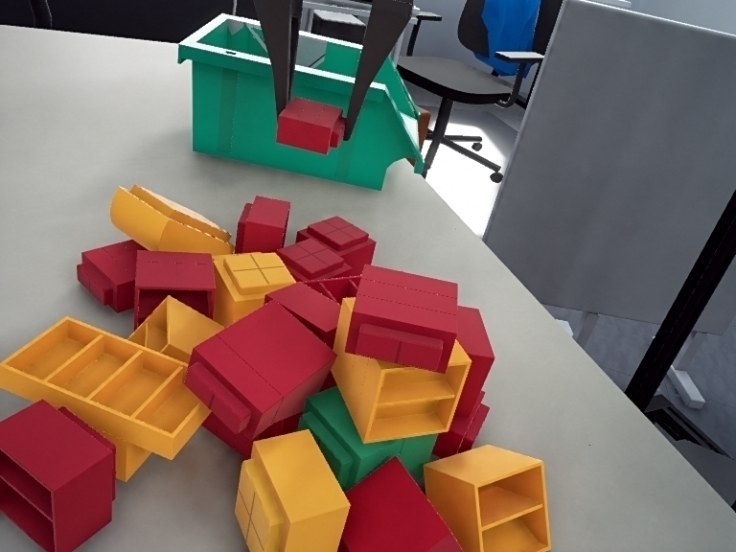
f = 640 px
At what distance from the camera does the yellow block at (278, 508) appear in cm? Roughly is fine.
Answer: 19
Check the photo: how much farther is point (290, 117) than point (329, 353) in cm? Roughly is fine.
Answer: 12
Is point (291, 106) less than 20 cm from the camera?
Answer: no
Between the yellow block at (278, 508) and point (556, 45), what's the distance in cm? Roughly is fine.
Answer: 130
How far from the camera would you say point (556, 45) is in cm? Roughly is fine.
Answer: 130
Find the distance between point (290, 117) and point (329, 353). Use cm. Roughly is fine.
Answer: 16
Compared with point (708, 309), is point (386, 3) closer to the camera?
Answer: yes
